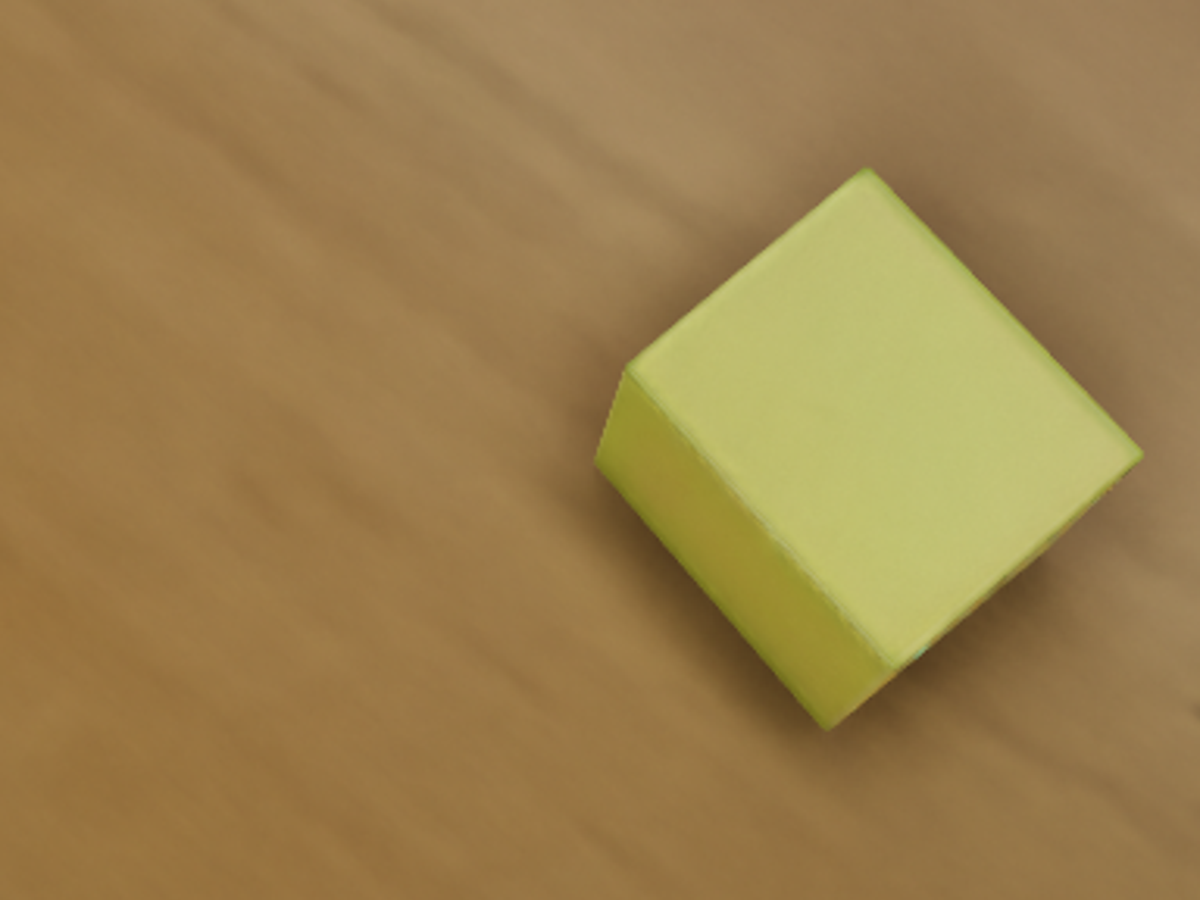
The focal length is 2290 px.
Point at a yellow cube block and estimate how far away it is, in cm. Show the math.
Position in the image: (832, 435)
Edge pixels: (722, 287), (987, 596)
Size in the image = sqrt((987 - 722)^2 + (596 - 287)^2) = 407 px
Real size: about 3.4 cm
Distance from the camera = focal length * real size / size in the image = 2290 * 3.4 / 407 = 19.1 cm
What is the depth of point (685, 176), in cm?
22.5
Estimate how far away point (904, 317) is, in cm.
19.2
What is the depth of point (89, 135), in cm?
23.1
